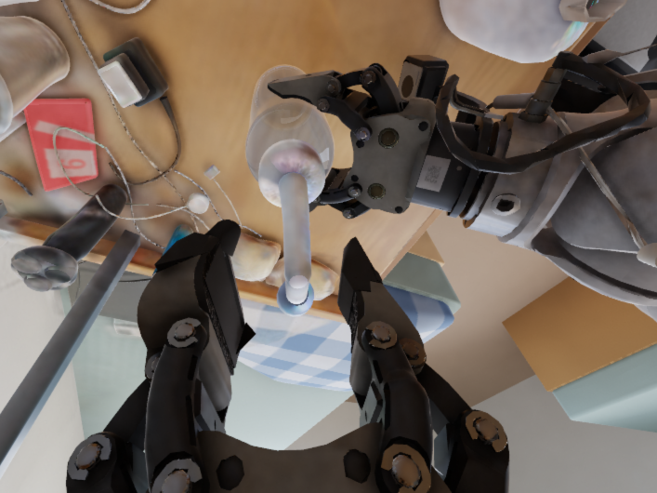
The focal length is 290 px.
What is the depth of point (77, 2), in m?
0.260
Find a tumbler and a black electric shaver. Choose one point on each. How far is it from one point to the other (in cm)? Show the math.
Tumbler: at (32, 72), depth ≈ 23.5 cm
Black electric shaver: at (69, 245), depth ≈ 29.1 cm
Difference across the image ≈ 13.9 cm
Depth difference = 29.1 - 23.5 = 5.6 cm
Total distance = √(difference across the image² + depth difference²) = √(13.9² + 5.6²) = 15.0 cm
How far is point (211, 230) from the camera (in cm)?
10.1
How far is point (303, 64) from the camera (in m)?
0.298
